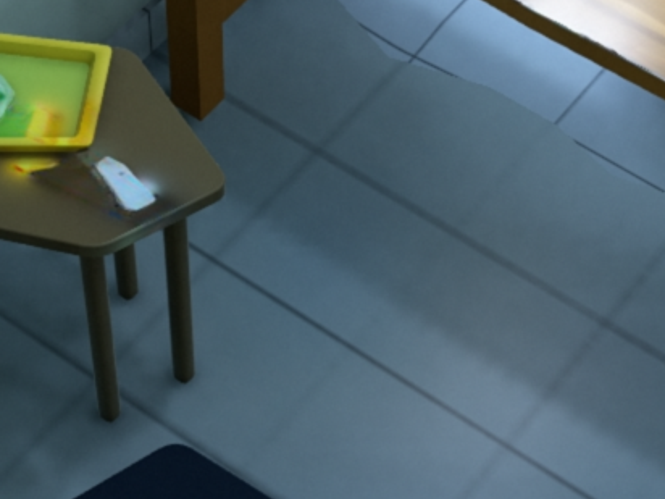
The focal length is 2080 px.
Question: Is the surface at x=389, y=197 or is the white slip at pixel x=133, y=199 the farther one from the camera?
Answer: the surface at x=389, y=197

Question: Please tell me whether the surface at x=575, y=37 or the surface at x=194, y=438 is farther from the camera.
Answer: The surface at x=194, y=438, I'd say.

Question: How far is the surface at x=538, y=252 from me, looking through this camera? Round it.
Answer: Depth: 343 centimeters.

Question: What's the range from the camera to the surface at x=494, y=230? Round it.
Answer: 345 centimeters from the camera.

